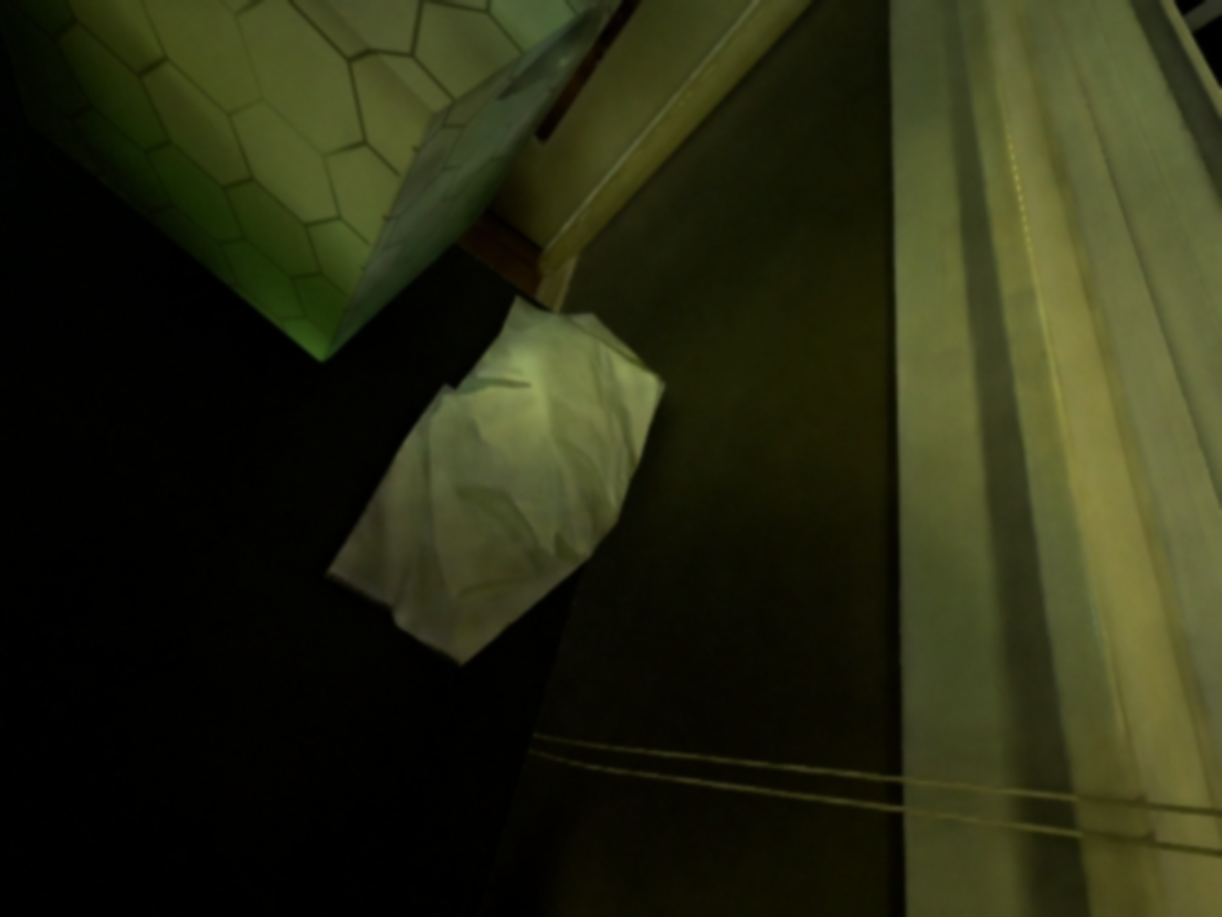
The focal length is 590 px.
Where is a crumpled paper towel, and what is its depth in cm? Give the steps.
Location: (566, 425)
Endpoints: (420, 419), (599, 542)
Size in pixels = √((599 - 420)² + (542 - 419)²) = 217 px
Physical size ≈ 10.7 cm
Distance from the camera = focal length · physical size / size in pixels = 590 · 10.7 / 217 = 29.1 cm
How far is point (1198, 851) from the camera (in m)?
0.14
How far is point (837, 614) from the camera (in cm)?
30.0
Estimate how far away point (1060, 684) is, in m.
0.18
